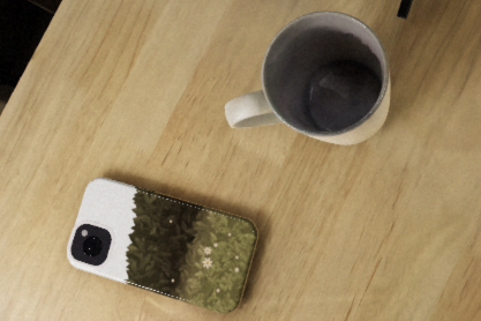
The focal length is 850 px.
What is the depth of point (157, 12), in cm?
72.4
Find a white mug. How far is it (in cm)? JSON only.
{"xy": [336, 60], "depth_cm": 67.5}
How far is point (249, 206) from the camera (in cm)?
67.8
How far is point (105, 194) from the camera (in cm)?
69.0
